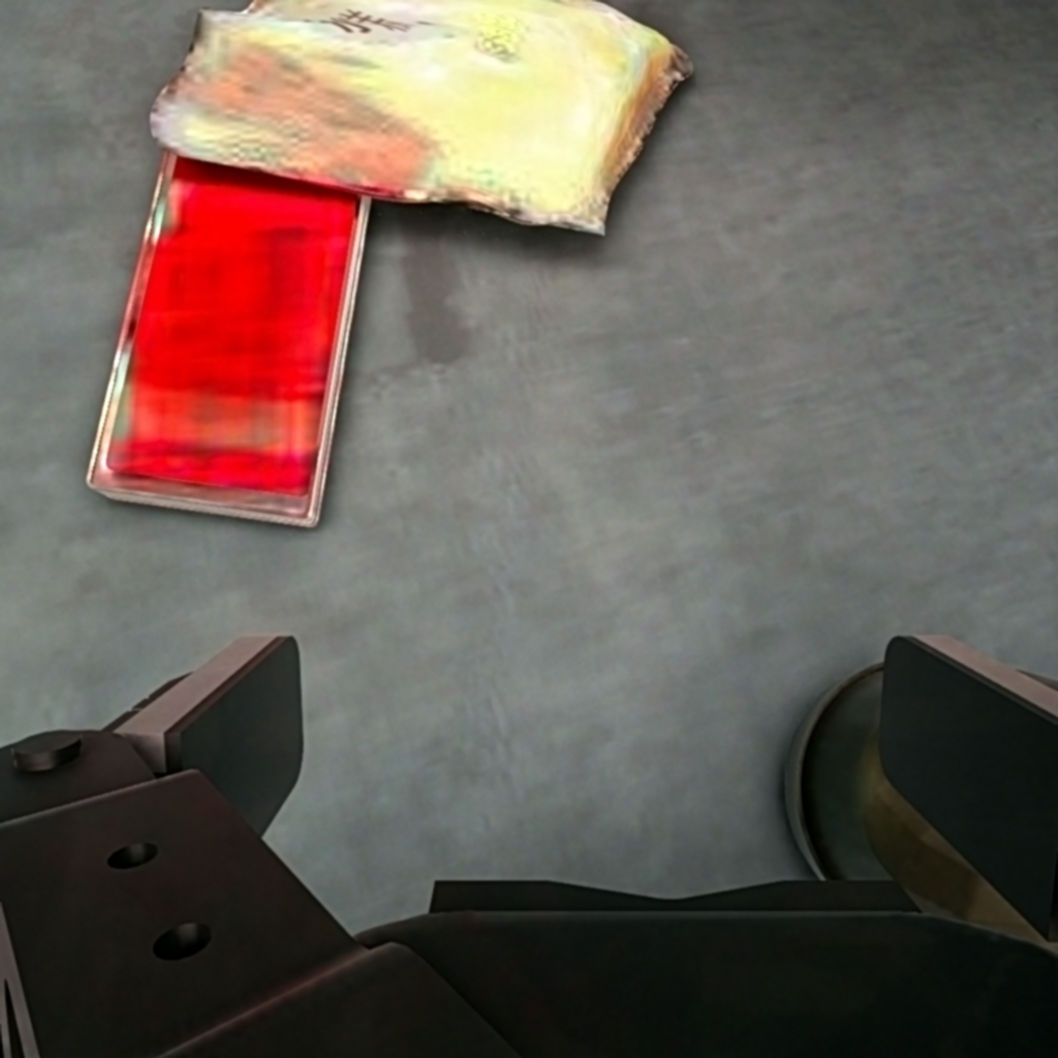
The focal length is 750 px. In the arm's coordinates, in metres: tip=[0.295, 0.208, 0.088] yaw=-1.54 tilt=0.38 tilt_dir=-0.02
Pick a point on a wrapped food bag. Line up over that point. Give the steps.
Wrapped food bag: pixel (457, 128)
Where the gripper would land: (549, 699)
Offset right in the image ≈ -0.031 m
Offset up in the image ≈ 0.189 m
Image right, in the arm's axes = (cos(yaw), sin(yaw)) = (cos(-1.54), sin(-1.54)) = (0.031, -1.000)
Image up, in the arm's axes = (-sin(yaw), cos(yaw)) = (1.000, 0.031)
Move = offset right × image right + offset up × image up = -0.031 × (0.031, -1.000) + 0.189 × (1.000, 0.031) = (0.188, 0.037) m
New position = tip + move = (0.295, 0.208) + (0.188, 0.037) = (0.483, 0.245) m
Length of the move = √(0.188² + 0.037²) = 0.192 m
Already lined up (within 0.02 m)? 0.192 ≥ 0.02, so no
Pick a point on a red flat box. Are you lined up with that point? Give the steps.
Red flat box: pixel (244, 245)
Where the gripper would land: (549, 699)
Offset right in the image ≈ -0.107 m
Offset up in the image ≈ 0.155 m
Image right, in the arm's axes = (cos(yaw), sin(yaw)) = (cos(-1.54), sin(-1.54)) = (0.031, -1.000)
Image up, in the arm's axes = (-sin(yaw), cos(yaw)) = (1.000, 0.031)
Move = offset right × image right + offset up × image up = -0.107 × (0.031, -1.000) + 0.155 × (1.000, 0.031) = (0.152, 0.112) m
New position = tip + move = (0.295, 0.208) + (0.152, 0.112) = (0.447, 0.320) m
Length of the move = √(0.152² + 0.112²) = 0.189 m
Lined up (within 0.02 m)? 0.189 ≥ 0.02, so no
